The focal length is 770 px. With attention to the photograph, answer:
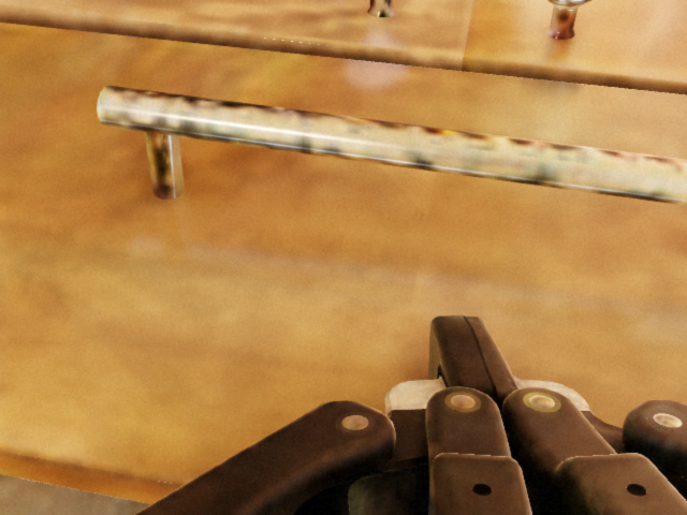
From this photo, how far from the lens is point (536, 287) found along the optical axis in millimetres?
205

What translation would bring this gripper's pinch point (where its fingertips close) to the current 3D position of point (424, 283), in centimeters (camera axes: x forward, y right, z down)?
(3.3, -0.2, -1.5)

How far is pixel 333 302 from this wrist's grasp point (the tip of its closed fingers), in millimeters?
39

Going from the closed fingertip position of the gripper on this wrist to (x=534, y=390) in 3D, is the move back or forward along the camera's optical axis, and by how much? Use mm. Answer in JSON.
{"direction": "back", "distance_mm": 43}

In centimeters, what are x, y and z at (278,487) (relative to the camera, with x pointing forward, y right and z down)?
(10.2, -0.9, 3.1)

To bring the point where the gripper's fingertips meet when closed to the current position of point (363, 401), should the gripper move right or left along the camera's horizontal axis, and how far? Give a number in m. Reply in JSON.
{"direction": "left", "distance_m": 0.020}

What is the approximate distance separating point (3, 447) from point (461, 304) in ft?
0.368

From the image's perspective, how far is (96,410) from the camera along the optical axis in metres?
0.168

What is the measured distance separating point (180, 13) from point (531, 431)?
0.911 feet

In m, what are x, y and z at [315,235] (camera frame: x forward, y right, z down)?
(0.220, -0.008, -0.006)

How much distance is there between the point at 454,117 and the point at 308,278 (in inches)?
4.06

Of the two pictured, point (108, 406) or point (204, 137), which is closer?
point (108, 406)

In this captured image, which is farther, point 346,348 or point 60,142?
point 60,142

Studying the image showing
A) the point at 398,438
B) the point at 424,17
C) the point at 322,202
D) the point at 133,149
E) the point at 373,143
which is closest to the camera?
the point at 398,438

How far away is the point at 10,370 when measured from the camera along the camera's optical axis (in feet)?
0.580

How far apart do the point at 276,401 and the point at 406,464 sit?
0.059 meters

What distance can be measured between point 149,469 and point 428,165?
0.105 meters

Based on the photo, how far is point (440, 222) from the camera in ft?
0.741

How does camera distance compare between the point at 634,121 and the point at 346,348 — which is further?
the point at 634,121

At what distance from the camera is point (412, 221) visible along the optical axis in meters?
0.226

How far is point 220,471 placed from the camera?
0.341 ft

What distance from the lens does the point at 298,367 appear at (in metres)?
0.180

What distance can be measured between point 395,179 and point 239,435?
108 millimetres

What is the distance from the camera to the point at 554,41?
0.329 m

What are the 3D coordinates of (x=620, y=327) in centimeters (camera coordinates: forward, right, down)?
(19.3, 7.0, 1.8)

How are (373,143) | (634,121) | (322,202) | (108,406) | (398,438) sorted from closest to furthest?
(398,438) < (108,406) < (373,143) < (322,202) < (634,121)

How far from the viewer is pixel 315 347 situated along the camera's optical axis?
185 millimetres
